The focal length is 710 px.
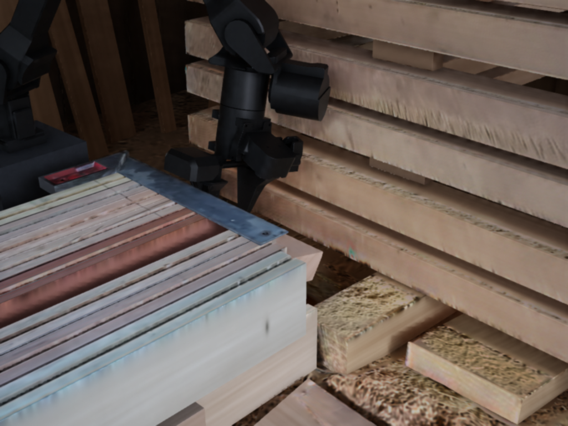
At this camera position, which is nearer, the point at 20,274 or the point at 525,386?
the point at 20,274

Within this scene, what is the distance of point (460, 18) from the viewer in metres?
0.731

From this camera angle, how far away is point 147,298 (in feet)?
2.169

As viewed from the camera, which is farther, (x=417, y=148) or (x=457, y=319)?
(x=457, y=319)

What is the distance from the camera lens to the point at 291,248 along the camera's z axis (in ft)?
2.790

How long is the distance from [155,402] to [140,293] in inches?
4.03

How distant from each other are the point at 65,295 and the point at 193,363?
6.12 inches

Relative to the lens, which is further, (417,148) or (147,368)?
(417,148)

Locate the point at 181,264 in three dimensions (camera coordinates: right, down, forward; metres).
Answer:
(-0.103, 0.052, 0.715)

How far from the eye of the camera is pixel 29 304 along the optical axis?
67.7 centimetres

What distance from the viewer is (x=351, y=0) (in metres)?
0.828

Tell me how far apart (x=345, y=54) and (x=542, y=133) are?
293 mm

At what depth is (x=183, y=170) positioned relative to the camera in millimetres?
840

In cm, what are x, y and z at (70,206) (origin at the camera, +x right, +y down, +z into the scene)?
(-25.0, -0.7, 83.6)

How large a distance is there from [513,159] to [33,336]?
51.3 centimetres

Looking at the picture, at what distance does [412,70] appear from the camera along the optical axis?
0.834 metres

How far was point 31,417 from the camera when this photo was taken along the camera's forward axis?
537 millimetres
